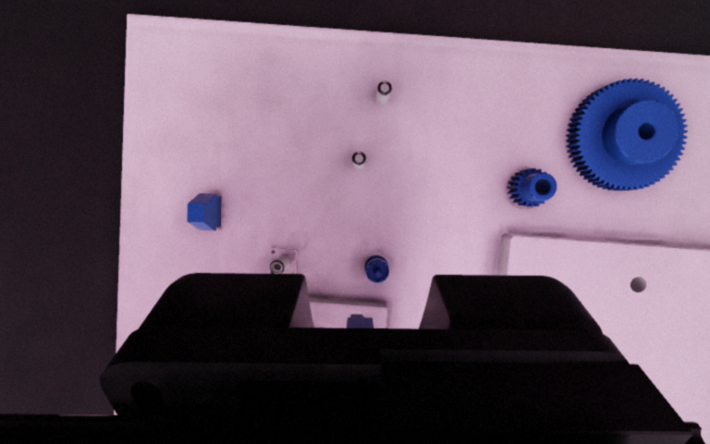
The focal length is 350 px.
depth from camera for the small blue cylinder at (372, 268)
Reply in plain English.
The small blue cylinder at (372, 268) lies at roughly 0.199 meters from the camera.
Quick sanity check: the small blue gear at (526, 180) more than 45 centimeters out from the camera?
Nope.
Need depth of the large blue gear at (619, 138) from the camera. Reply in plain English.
The large blue gear at (619, 138) has a depth from the camera of 0.186 meters.
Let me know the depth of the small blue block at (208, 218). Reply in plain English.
The camera sees the small blue block at (208, 218) at a depth of 0.191 meters.
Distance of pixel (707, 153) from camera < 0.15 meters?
Nope.
